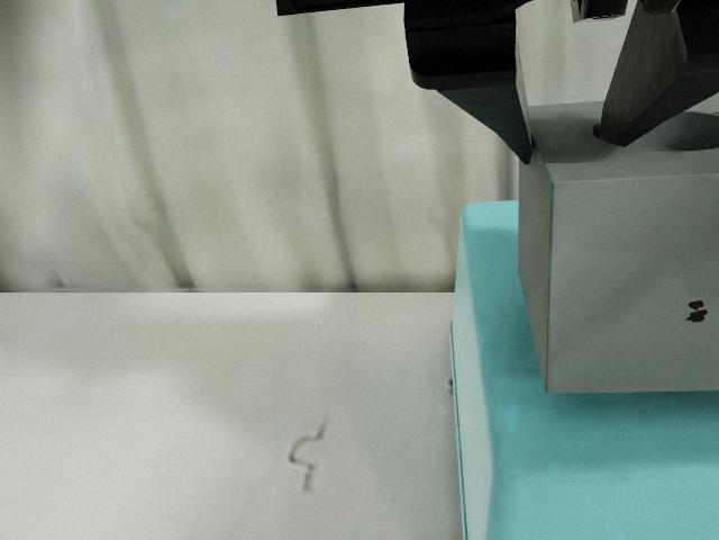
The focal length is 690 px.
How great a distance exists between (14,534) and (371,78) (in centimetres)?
35.5

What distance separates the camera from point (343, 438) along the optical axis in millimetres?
413

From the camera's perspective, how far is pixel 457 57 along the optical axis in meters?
0.190

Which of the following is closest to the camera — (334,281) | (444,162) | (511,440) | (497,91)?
(497,91)

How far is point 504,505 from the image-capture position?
0.793 ft

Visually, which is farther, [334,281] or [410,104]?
[334,281]

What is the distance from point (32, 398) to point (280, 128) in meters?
0.257

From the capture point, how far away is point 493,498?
246 mm

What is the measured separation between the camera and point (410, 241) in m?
0.539

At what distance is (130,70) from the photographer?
0.511 meters

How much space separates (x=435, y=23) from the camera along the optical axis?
181 mm

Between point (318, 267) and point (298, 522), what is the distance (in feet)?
0.800

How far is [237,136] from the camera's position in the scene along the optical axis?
51.7 cm

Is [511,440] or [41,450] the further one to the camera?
[41,450]

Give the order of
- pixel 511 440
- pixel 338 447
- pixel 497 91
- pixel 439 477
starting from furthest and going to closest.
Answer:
pixel 338 447, pixel 439 477, pixel 511 440, pixel 497 91

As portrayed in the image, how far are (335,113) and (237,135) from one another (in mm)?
77

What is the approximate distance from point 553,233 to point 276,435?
25.8 centimetres

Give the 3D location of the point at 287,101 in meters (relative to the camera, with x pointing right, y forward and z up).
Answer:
(-0.052, 0.499, 0.121)

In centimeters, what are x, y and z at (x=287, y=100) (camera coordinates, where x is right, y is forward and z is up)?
(-5.2, 49.8, 12.2)

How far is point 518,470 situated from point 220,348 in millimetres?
315

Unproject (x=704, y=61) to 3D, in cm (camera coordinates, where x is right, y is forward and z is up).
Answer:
(8.9, 17.9, 5.4)

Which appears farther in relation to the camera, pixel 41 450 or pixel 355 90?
pixel 355 90

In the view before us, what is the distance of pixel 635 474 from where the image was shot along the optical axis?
9.10 inches
